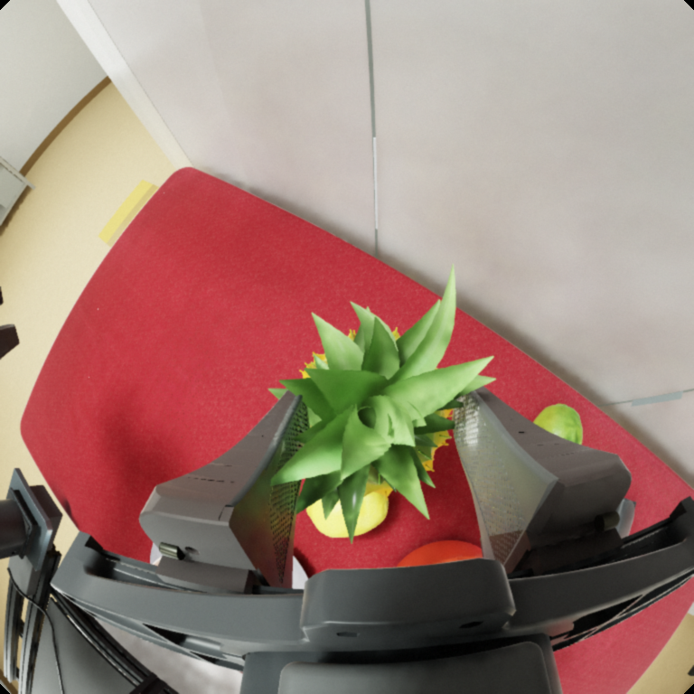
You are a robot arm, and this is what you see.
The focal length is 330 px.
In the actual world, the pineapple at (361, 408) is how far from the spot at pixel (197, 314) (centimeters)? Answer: 35.6 centimeters
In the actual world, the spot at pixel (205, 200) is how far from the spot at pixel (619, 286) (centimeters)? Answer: 53.7 centimeters
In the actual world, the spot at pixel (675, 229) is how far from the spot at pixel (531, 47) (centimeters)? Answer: 13.9 centimeters
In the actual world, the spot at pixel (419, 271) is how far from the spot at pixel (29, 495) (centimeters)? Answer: 67.0 centimeters
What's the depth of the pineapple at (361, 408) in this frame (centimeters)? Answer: 12.2 centimeters
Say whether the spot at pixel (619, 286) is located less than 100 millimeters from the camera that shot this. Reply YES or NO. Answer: NO
